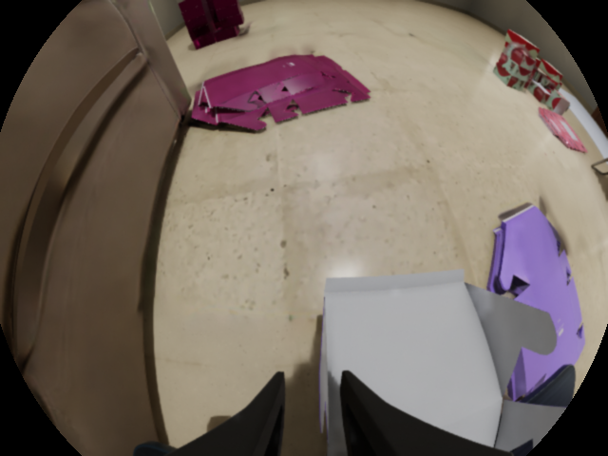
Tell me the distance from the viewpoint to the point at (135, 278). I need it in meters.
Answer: roughly 0.314 m
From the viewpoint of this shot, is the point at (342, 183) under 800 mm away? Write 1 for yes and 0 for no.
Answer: 1
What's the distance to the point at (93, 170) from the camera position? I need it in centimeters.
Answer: roughly 22.7 cm
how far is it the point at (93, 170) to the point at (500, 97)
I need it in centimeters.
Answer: roughly 129.0 cm
